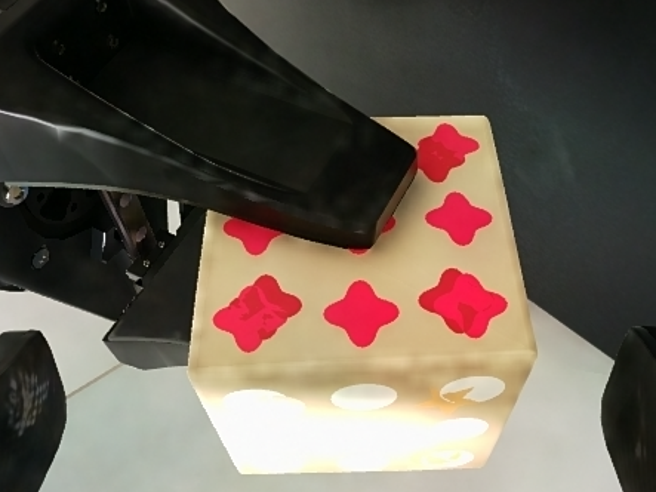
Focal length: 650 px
point (168, 252) range from camera - 0.187 m
range to the puzzle cube at (344, 357) - 0.102 m
depth reading for point (271, 258) - 0.113 m
point (434, 351) camera distance - 0.102 m
point (168, 252) distance from the puzzle cube at (344, 357) - 0.099 m
